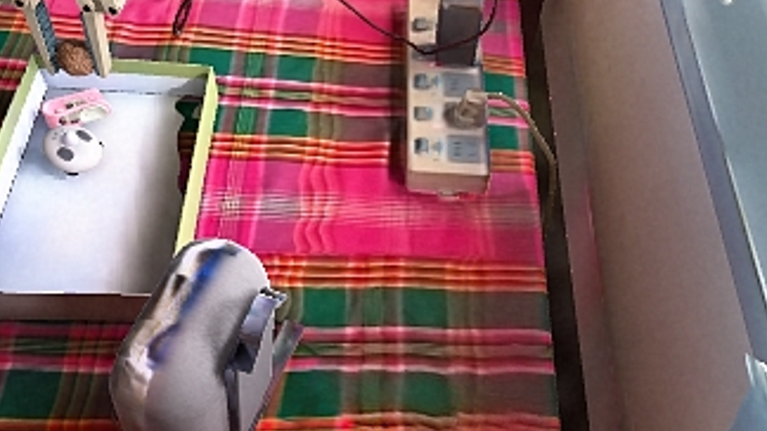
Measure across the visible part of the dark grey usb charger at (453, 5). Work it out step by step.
Actual size ≈ 4.1 cm
Edge pixels: (437, 5), (482, 5)
Apparent size = 482 − 437 = 45 px
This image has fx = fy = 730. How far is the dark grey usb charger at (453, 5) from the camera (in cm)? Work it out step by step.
Depth = focal length × actual size ÷ apparent size = 730 × 4.1 ÷ 45 = 66.5 cm
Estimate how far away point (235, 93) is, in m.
0.697
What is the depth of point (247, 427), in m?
0.505
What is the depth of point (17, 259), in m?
0.569
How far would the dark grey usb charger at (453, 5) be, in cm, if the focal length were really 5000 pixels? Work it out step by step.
Depth = focal length × actual size ÷ apparent size = 5000 × 4.1 ÷ 45 = 455.6 cm
